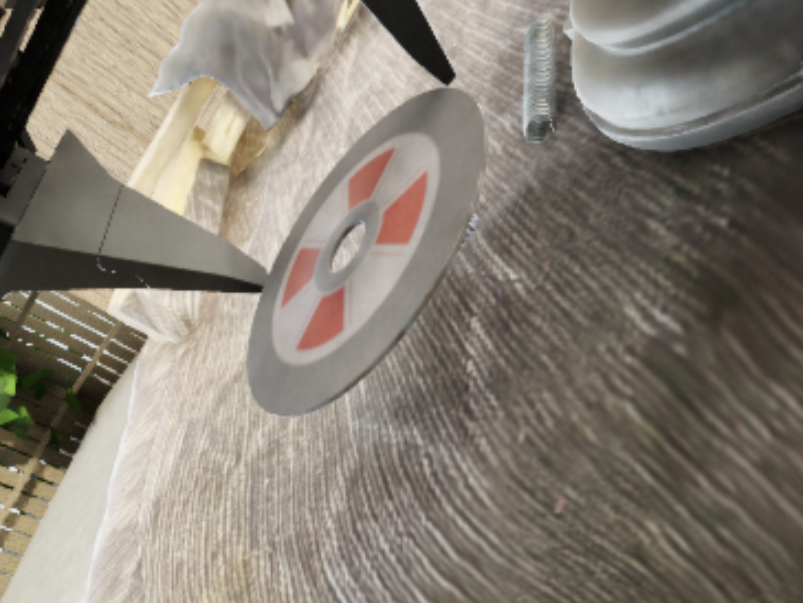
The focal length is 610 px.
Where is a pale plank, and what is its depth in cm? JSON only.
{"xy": [223, 130], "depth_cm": 60.2}
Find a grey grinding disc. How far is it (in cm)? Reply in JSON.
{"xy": [350, 333], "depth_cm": 14.4}
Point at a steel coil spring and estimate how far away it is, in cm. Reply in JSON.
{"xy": [542, 64], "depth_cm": 23.9}
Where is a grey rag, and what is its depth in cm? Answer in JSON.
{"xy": [256, 29], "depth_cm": 54.0}
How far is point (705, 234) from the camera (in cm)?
15.1
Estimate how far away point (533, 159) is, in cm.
23.0
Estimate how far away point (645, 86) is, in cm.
15.9
